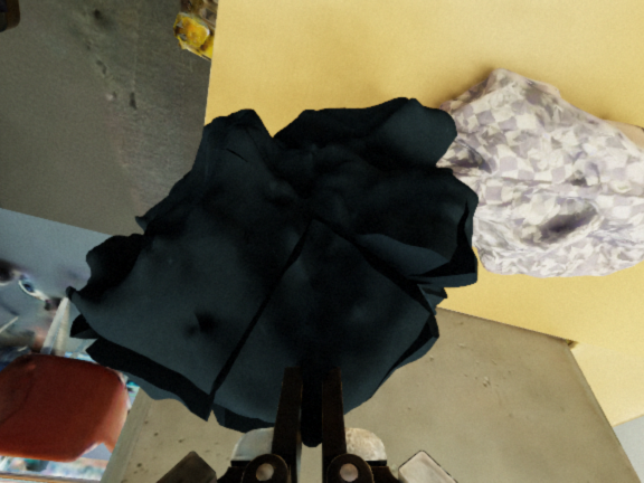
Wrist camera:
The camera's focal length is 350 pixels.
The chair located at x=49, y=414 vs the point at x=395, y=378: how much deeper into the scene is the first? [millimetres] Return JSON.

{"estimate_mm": 923}

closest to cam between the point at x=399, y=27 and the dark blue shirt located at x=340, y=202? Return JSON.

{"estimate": "dark blue shirt located at x=340, y=202"}

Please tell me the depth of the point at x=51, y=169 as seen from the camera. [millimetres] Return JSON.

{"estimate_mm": 1334}

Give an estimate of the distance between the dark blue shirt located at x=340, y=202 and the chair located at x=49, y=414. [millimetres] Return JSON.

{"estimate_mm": 1843}

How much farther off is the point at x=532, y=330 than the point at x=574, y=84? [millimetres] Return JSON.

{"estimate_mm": 325}

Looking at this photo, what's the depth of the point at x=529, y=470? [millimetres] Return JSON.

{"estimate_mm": 480}

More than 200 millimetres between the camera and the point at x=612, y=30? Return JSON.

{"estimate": true}

